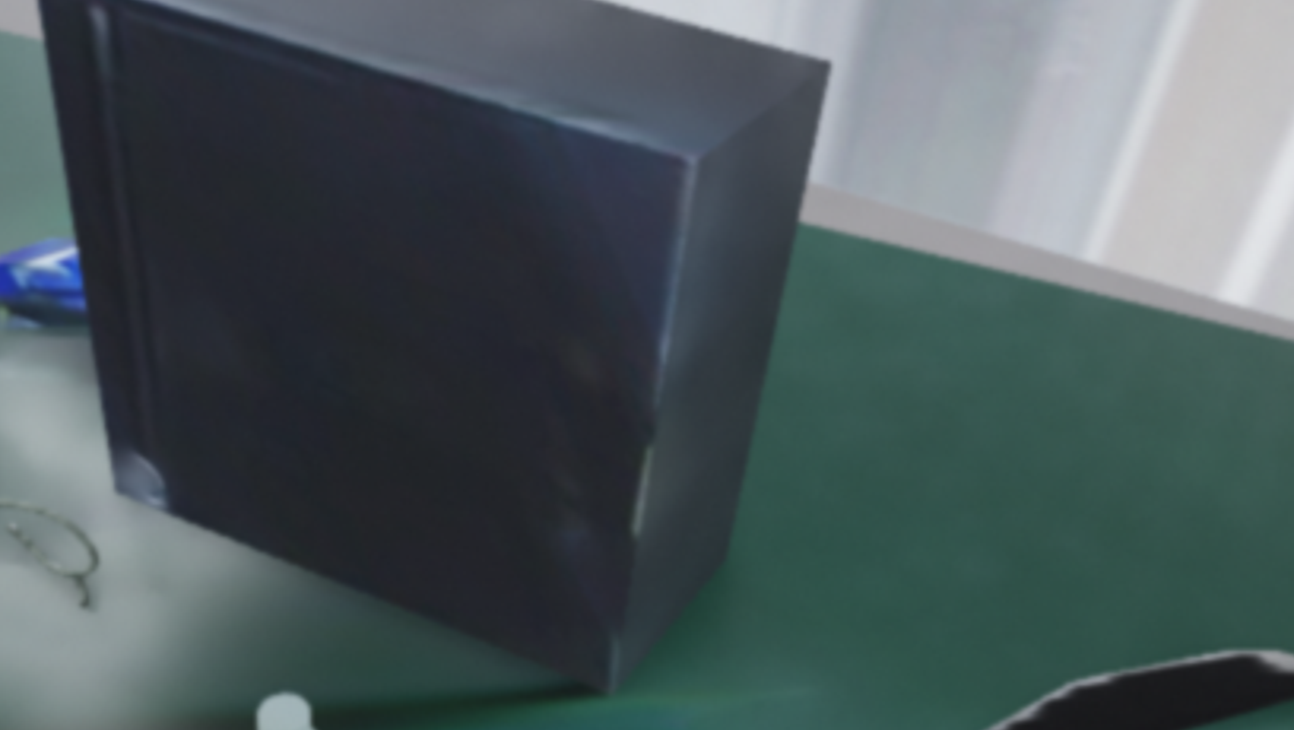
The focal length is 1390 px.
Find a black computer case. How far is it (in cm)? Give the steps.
Location: (534, 426)
Edge pixels: (70, 201), (760, 388)
Size in the image = √((760 - 70)² + (388 - 201)²) = 715 px
Physical size ≈ 49.3 cm
Depth = focal length · physical size / size in the image = 1390 · 49.3 / 715 = 95.8 cm
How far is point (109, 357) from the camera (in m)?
1.036
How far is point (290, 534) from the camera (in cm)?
106.6
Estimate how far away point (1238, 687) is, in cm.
107.3
